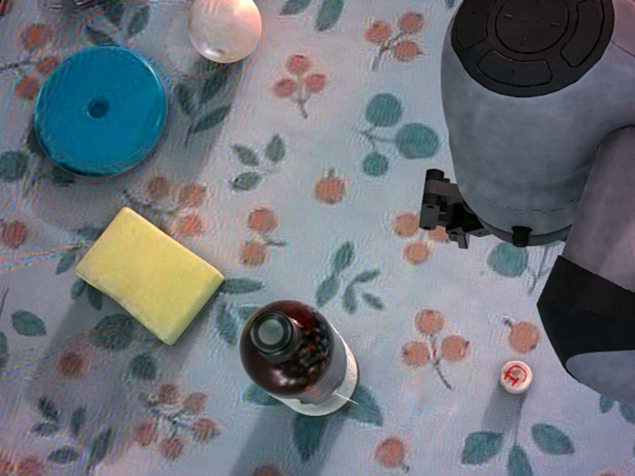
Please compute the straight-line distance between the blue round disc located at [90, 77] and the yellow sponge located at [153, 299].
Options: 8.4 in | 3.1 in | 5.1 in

8.4 in

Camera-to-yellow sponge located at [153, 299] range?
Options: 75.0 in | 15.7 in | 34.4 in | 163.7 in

34.4 in

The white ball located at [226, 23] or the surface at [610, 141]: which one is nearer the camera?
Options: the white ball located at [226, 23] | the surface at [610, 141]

the surface at [610, 141]

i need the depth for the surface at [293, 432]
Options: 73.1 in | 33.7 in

33.7 in

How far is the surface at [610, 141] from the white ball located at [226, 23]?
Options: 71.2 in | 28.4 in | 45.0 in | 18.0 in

18.0 in

